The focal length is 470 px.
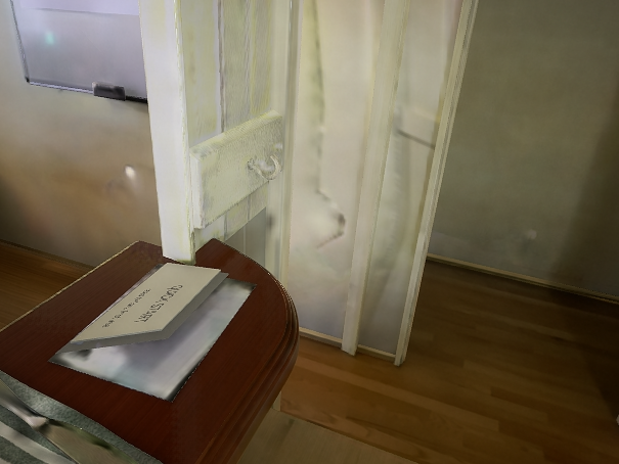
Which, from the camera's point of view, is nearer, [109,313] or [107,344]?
[107,344]

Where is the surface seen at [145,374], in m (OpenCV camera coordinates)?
(-0.145, 0.127, 0.416)

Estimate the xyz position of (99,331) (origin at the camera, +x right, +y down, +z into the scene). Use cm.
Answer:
(-20.4, 9.7, 45.6)

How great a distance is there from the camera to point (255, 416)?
0.41m

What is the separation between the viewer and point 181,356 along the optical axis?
439mm

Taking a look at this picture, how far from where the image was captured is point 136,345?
1.464 ft

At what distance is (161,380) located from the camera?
1.349 feet

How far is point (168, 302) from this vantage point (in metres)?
0.51

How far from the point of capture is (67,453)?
331 millimetres

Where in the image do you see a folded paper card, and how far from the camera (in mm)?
(138,336), 457 mm

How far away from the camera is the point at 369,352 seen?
6.605 ft

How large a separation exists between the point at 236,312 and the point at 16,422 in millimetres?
214

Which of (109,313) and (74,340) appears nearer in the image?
(74,340)

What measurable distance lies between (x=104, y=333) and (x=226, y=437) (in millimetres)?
168

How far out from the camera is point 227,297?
0.52m

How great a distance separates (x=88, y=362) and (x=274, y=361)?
16.8 centimetres

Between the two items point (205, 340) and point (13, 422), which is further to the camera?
point (205, 340)

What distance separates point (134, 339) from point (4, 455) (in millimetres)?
140
